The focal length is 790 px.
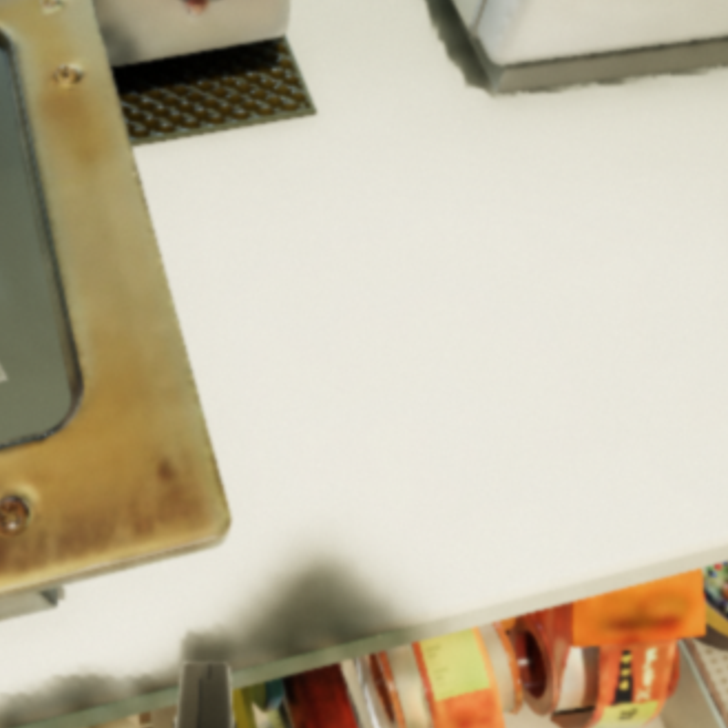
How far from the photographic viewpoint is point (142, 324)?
18.2cm

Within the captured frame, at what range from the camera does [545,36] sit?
0.292 m

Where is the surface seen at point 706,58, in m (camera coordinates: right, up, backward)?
(0.126, 0.118, -0.338)

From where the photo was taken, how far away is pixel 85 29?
22.1 cm

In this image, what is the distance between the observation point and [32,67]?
0.211 metres

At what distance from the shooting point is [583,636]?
346mm

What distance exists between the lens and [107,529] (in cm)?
15.8

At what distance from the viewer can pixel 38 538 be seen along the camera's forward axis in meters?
0.155

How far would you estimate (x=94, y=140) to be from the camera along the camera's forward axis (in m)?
0.204

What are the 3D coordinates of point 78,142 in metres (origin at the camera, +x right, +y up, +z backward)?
(-0.079, 0.060, -0.202)

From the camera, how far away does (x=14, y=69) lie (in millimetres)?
212
